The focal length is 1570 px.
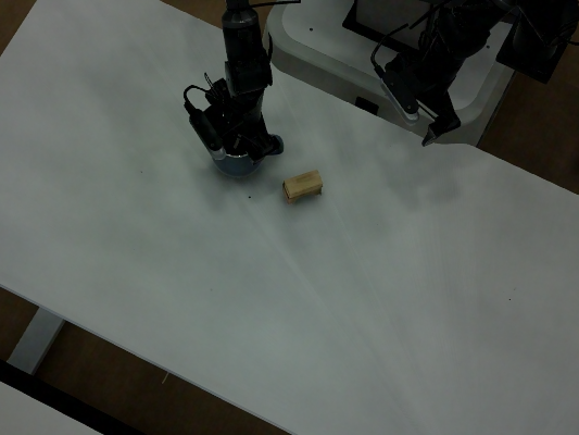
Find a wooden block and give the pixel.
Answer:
(301, 187)

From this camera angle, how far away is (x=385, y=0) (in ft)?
10.072

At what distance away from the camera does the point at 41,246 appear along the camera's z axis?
2657mm

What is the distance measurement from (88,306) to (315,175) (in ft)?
1.442

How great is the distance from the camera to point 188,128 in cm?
274.0

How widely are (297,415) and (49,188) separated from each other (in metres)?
0.580

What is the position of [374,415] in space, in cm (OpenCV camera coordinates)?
(13.8, 32.2, 256.0)

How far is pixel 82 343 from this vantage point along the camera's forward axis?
3.370 metres

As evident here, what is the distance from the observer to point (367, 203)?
2.694 meters

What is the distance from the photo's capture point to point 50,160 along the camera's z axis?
271.4cm

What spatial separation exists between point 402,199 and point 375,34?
1.978 feet

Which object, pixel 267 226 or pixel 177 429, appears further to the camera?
pixel 177 429

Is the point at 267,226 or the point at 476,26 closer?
the point at 476,26

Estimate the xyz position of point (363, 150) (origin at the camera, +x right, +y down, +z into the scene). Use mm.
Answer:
(128, -116, 2730)

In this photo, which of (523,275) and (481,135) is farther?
(481,135)

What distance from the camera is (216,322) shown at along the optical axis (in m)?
2.613

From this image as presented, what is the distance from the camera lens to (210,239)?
266.6 centimetres

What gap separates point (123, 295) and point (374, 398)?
1.481 feet
